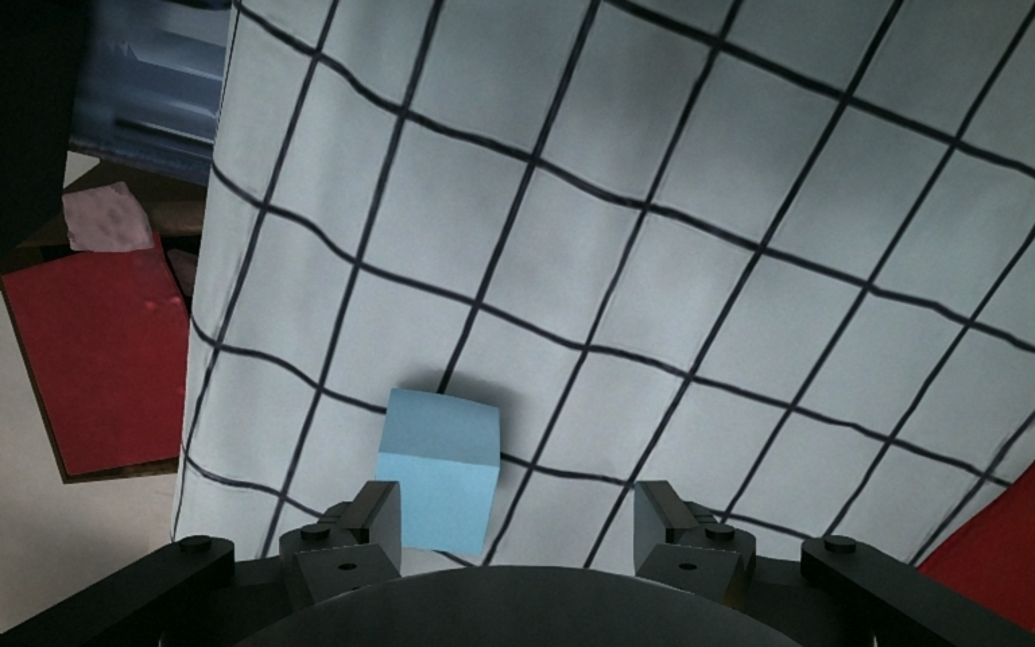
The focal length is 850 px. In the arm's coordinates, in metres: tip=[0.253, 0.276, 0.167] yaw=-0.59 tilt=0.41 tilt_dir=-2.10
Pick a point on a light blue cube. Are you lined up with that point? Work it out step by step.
Light blue cube: pixel (438, 511)
Where the gripper would land: (510, 337)
Gap right in the image: about -0.022 m
Gap up in the image: about -0.042 m
Image right, in the arm's axes = (cos(yaw), sin(yaw)) = (cos(-0.59), sin(-0.59)) = (0.831, -0.556)
Image up, in the arm's axes = (-sin(yaw), cos(yaw)) = (0.556, 0.831)
Move = gap right * image right + gap up * image up = -0.022 * (0.831, -0.556) + (-0.042) * (0.556, 0.831) = (-0.042, -0.023) m
Goal = tip + move = (0.253, 0.276) + (-0.042, -0.023) = (0.211, 0.253) m
Distance to move = sqrt((-0.042)^2 + (-0.023)^2) = 0.048 m
Lined up (within 0.02 m)? 0.048 >= 0.02, so no
